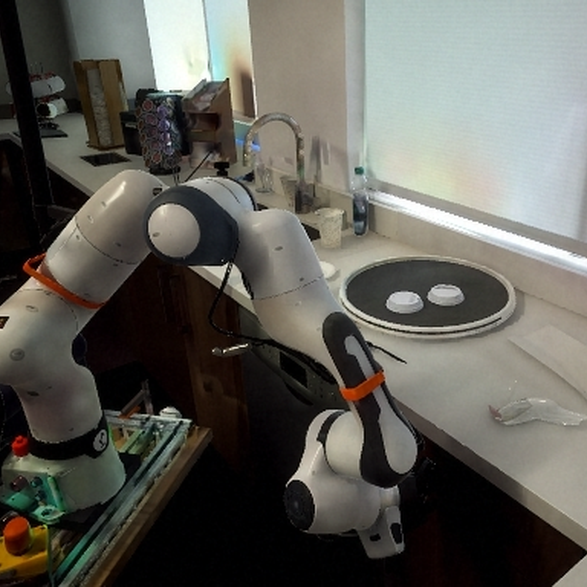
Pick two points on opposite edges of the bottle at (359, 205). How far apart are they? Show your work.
True size: about 22.5 cm
Edge pixels: (359, 167), (359, 235)
Apparent size = 235 - 167 = 68 px
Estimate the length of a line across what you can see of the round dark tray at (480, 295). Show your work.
True size: about 44.7 cm
Edge pixels: (339, 297), (515, 297)
Apparent size = 515 - 339 = 176 px
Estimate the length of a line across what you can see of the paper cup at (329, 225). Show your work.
True size: about 13.1 cm
Edge pixels: (329, 207), (329, 247)
Apparent size = 247 - 207 = 40 px
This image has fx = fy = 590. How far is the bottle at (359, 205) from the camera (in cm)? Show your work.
Depth = focal length * true size / apparent size = 590 * 22.5 / 68 = 195.2 cm
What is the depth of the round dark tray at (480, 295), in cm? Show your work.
Depth = focal length * true size / apparent size = 590 * 44.7 / 176 = 149.8 cm
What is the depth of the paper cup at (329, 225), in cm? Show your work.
Depth = focal length * true size / apparent size = 590 * 13.1 / 40 = 193.2 cm
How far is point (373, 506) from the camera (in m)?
0.893
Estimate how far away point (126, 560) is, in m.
1.038
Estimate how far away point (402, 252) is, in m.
1.864
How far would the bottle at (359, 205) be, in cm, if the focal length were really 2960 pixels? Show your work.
Depth = focal length * true size / apparent size = 2960 * 22.5 / 68 = 979.4 cm
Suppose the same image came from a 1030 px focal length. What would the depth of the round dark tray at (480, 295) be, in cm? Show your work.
Depth = focal length * true size / apparent size = 1030 * 44.7 / 176 = 261.6 cm
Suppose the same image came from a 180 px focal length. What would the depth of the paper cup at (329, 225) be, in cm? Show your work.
Depth = focal length * true size / apparent size = 180 * 13.1 / 40 = 59.0 cm
